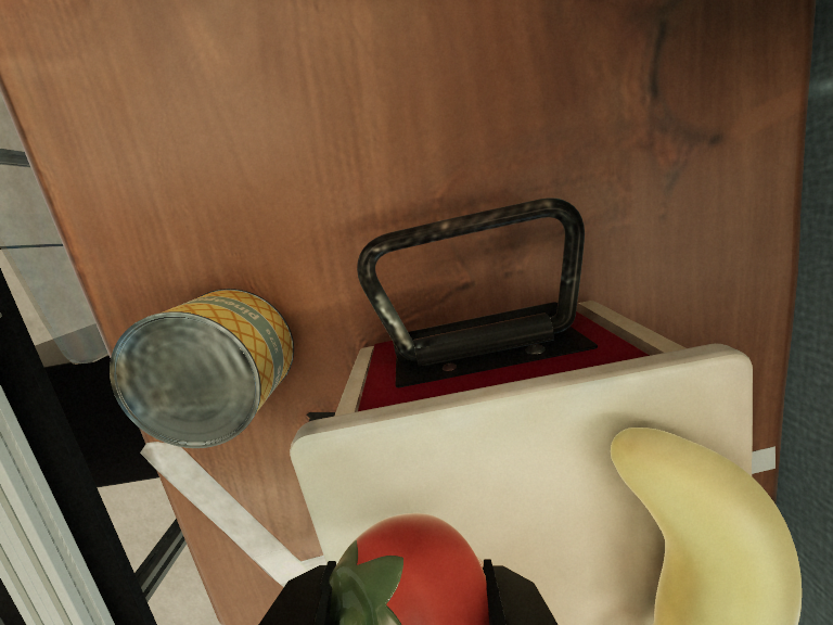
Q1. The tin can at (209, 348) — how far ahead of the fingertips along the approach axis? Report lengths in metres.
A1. 0.084 m

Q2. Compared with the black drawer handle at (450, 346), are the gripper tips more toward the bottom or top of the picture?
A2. Bottom

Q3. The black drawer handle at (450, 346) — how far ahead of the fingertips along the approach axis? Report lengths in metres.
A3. 0.085 m

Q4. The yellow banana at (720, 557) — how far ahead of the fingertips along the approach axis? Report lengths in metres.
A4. 0.007 m

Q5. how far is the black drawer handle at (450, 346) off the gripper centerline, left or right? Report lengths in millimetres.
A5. Right 17 mm

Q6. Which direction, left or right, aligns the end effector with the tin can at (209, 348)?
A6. Left

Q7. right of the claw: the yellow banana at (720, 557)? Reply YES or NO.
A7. YES

